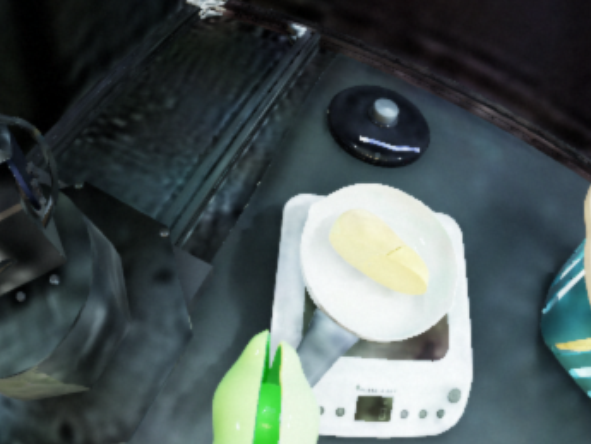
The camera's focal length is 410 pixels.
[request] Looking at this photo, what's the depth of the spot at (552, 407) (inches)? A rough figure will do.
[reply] 12 inches
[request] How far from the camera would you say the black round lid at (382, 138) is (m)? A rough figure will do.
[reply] 0.40 meters
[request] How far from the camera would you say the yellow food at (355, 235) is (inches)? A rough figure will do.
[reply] 11 inches
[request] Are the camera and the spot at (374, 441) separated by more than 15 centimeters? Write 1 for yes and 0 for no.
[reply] 1
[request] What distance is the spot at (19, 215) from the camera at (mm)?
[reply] 147 millimeters
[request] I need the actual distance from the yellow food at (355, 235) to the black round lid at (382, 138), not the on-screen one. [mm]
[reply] 166 millimeters
